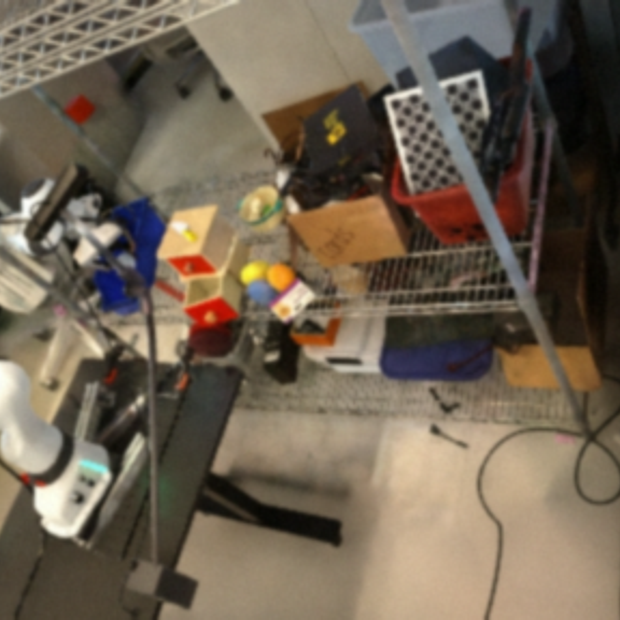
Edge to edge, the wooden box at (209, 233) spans 0.2 meters.
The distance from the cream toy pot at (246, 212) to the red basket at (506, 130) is 0.9 meters.
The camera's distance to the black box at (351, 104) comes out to 1.6 meters.
